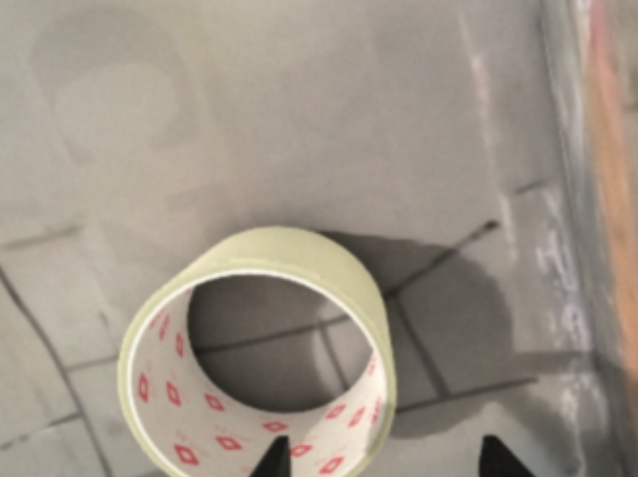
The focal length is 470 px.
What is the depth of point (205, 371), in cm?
19.6
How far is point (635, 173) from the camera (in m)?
0.134
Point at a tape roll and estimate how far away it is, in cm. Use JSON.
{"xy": [171, 401], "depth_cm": 16.6}
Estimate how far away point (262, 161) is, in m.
0.173
